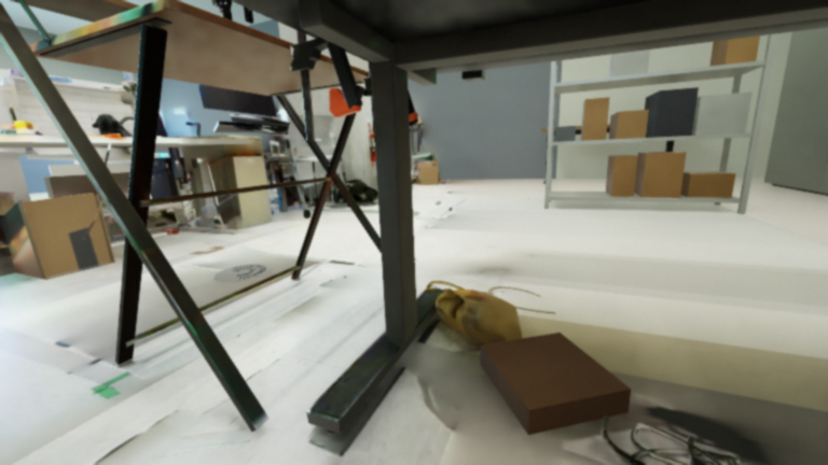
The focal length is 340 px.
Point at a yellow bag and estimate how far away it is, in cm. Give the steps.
Position in the image: (481, 325)
Edge pixels: (438, 297), (521, 334)
Size in pixels = sqrt((521 - 438)^2 + (334 - 297)^2) = 91 px
Real size ≈ 24.8 cm
Depth = focal length * real size / size in pixels = 340 * 24.8 / 91 = 92.7 cm
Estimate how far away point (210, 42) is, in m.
0.652
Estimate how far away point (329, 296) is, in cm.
119.0
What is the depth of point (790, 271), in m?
1.245
